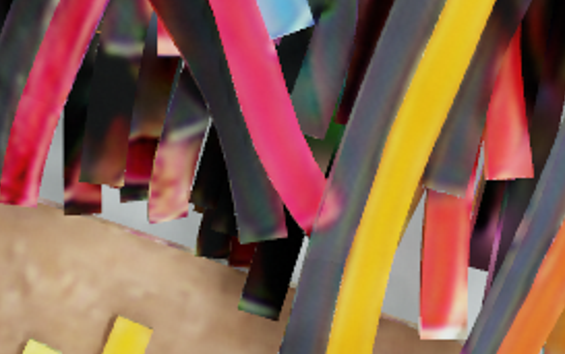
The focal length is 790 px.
Q: Given the point at (164, 27) and the point at (156, 292), return the one closer to the camera.
A: point at (164, 27)
Q: From this vantage point, how far off is the point at (158, 94) (m)? Number only.
A: 0.170
Q: Estimate the camera's range to the point at (27, 98). [m] Number only.
A: 0.156
Q: Estimate how far the point at (448, 257) lies from the point at (156, 292) in the physical scene. [m] Number only.
A: 0.066
Q: How far does the camera sit from the point at (448, 257) (m)? Number only.
A: 0.166
